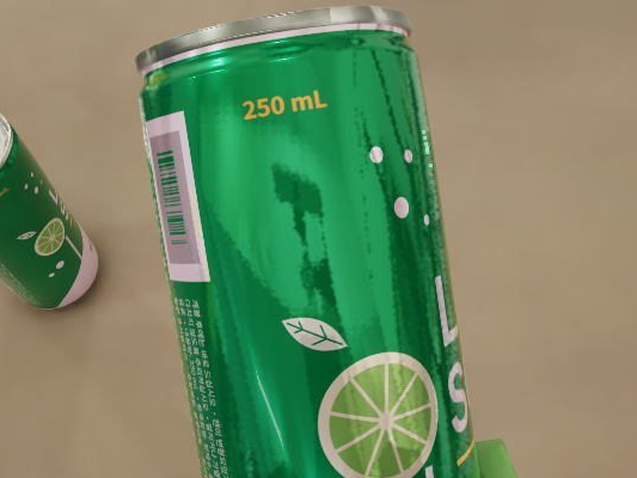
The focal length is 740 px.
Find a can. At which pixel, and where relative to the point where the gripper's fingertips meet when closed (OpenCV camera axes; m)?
(313,97), offset (-0.007, -0.076, -0.048)

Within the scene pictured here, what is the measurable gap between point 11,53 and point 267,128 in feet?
1.600

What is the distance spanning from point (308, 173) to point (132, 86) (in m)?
0.434

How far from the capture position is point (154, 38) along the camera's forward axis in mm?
535

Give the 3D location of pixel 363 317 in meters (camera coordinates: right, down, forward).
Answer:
(0.007, 0.012, 0.115)

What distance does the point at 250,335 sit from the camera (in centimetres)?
11.7

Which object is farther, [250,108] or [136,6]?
[136,6]

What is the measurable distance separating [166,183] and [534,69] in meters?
0.438

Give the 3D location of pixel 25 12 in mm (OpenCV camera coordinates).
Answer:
(-220, -170, 551)

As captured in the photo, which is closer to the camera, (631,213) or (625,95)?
(631,213)

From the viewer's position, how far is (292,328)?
0.115 metres

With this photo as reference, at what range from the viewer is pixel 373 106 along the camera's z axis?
116mm

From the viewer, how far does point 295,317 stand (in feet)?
0.375

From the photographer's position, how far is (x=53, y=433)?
0.404m

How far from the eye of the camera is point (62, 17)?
54.8 centimetres

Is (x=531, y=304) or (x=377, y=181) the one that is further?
(x=531, y=304)

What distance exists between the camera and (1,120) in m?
0.339

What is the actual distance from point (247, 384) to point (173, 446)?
302 mm
